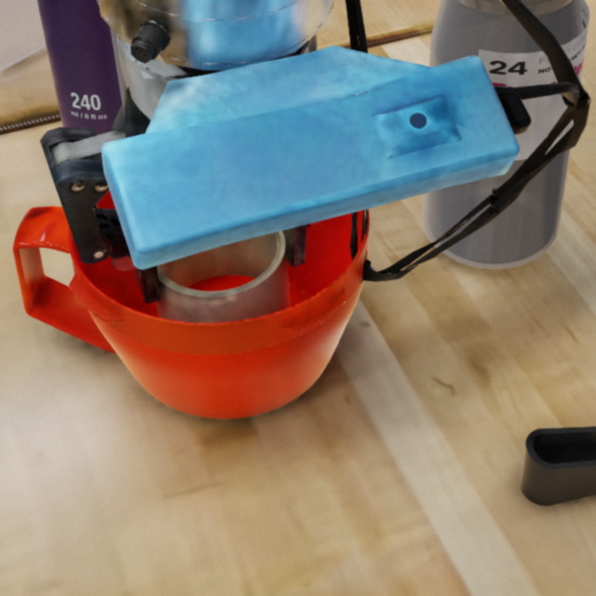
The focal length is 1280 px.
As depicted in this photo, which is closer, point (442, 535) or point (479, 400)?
point (442, 535)

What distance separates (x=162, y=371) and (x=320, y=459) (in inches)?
3.28

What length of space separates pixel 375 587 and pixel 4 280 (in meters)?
0.269

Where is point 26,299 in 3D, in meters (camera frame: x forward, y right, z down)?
(0.606, -0.128, 0.001)

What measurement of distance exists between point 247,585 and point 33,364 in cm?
16.9

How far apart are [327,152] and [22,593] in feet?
0.788

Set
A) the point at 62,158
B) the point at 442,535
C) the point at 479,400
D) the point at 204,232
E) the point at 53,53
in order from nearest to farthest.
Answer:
the point at 204,232 < the point at 62,158 < the point at 442,535 < the point at 479,400 < the point at 53,53

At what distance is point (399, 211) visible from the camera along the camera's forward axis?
2.311 feet

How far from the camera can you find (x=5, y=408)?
0.608 meters

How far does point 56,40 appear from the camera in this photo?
0.645m

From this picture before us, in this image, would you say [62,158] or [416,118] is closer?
[416,118]

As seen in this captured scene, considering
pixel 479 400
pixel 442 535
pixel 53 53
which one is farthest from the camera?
pixel 53 53

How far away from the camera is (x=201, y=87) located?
0.424 m

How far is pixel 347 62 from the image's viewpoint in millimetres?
434

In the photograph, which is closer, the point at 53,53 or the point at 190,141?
the point at 190,141

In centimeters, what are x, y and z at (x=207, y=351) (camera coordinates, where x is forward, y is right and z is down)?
(53.8, -3.8, 2.2)

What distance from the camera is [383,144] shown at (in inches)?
16.54

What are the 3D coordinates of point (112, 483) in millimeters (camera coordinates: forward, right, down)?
(573, -83, 83)

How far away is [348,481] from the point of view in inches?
22.42

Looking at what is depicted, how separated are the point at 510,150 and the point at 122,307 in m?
0.189

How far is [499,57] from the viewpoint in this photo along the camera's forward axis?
0.572 meters

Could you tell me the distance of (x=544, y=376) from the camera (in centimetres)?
61.2

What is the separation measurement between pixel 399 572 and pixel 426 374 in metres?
0.114
